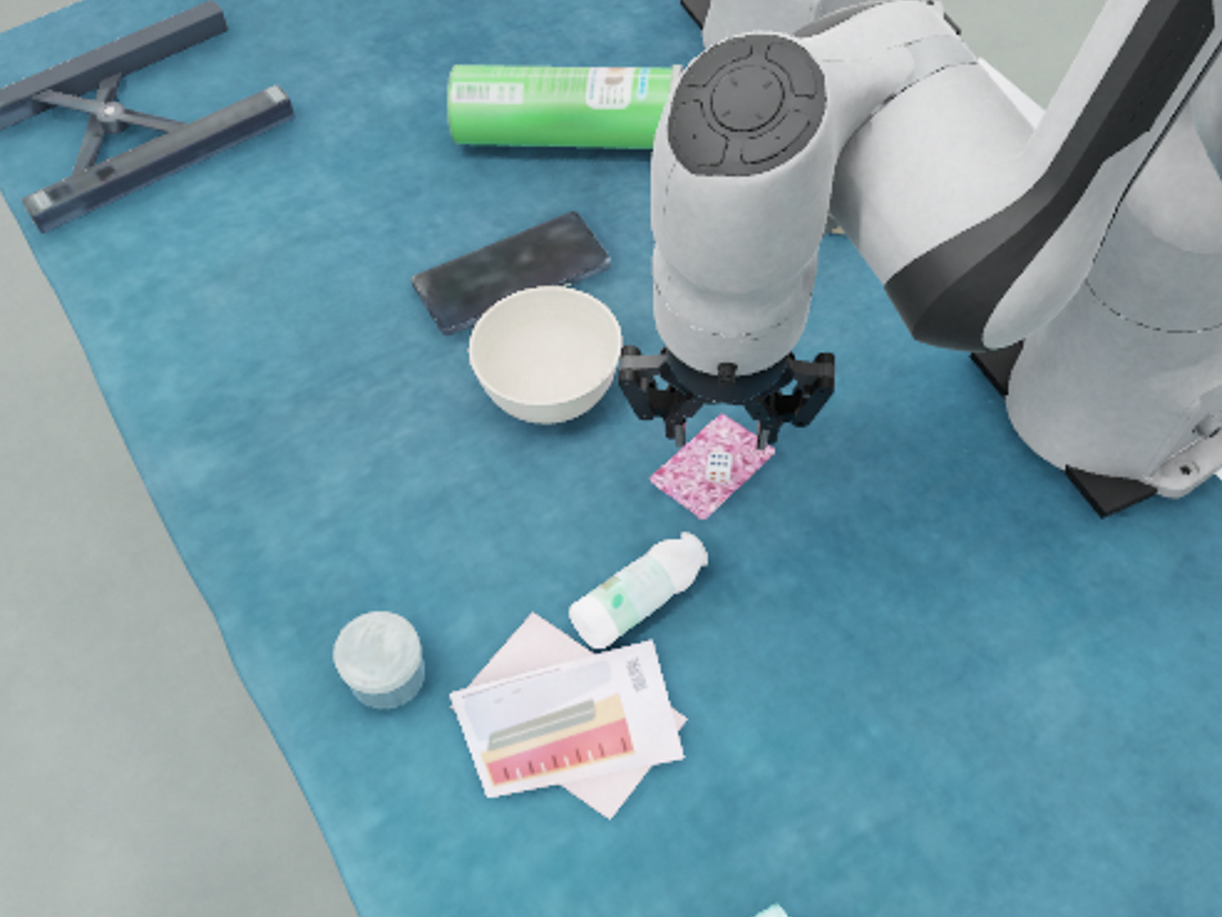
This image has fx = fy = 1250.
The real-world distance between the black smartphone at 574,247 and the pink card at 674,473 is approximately 24.5 centimetres.
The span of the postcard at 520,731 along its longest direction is 14.0 centimetres.
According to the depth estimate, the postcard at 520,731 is 84.8 centimetres from the camera.
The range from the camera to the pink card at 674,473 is 94.3 centimetres.
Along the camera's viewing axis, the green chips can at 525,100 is 107.2 centimetres out.
